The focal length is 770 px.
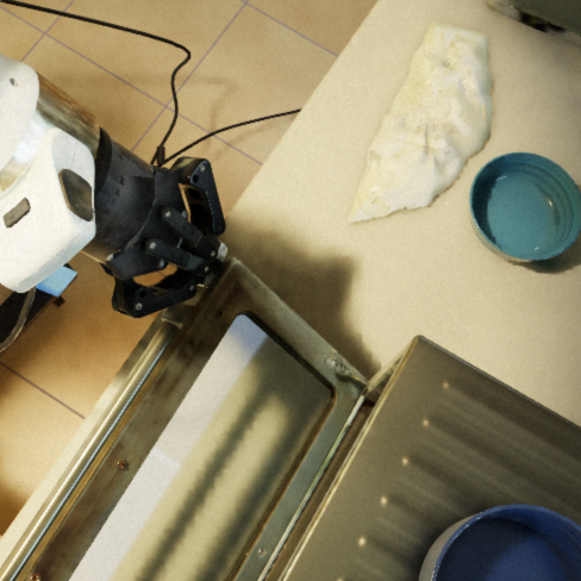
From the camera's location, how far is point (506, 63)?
0.887 metres

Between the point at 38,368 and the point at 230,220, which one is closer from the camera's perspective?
the point at 230,220

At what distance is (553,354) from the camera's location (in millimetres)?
789

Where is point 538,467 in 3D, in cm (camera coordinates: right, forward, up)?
(15.8, 49.5, -11.3)

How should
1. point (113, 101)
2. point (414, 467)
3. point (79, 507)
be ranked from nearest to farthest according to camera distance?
1. point (414, 467)
2. point (79, 507)
3. point (113, 101)

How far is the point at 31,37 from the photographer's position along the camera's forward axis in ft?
6.211

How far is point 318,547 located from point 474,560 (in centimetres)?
9.5

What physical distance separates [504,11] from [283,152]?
31.2cm

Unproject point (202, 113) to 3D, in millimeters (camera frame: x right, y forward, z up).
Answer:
(-212, 1873, 427)

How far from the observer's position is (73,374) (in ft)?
5.443

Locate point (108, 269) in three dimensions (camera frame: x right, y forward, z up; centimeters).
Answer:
(-12.7, 53.6, 1.5)

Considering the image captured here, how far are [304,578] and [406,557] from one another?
0.064 meters

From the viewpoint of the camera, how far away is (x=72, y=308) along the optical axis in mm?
1702

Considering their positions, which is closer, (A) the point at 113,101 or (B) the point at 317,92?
(B) the point at 317,92

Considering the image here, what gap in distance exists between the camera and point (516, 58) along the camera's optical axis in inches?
35.04

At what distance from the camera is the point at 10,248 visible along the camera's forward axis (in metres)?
0.430

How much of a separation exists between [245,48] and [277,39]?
8.5 centimetres

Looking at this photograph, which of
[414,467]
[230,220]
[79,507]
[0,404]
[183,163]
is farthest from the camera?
[0,404]

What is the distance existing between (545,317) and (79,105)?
20.94 inches

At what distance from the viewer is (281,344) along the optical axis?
24.72 inches

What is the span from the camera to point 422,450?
0.492 m

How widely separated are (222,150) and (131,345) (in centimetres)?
51.7

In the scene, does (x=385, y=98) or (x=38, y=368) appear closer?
(x=385, y=98)
